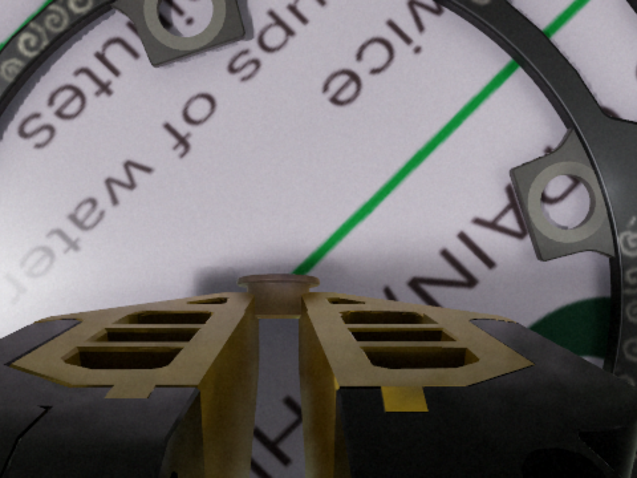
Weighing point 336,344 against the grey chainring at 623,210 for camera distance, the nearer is point 336,344.
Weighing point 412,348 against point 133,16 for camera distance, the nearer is point 412,348.
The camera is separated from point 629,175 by 5 in.
